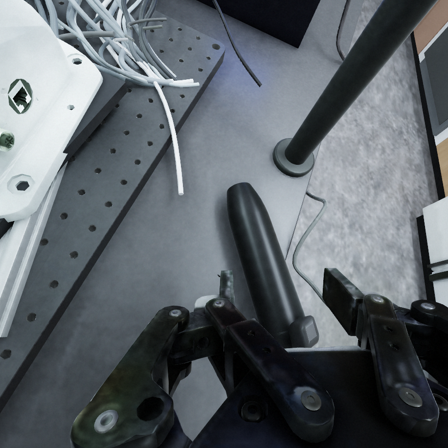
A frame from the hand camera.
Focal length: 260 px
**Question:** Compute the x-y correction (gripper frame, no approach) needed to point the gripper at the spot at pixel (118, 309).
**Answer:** 12.0 centimetres left, 4.5 centimetres down

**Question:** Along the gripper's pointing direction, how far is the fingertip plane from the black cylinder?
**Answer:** 5.8 centimetres

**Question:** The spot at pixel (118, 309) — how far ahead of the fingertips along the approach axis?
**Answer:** 4.7 centimetres

